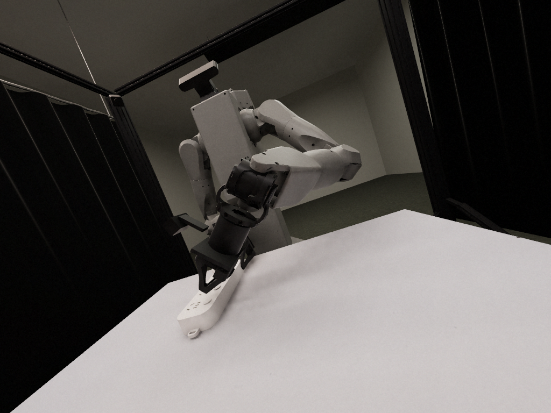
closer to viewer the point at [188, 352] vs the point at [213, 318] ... The point at [188, 352]
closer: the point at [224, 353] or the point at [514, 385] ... The point at [514, 385]
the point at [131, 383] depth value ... 0.237 metres
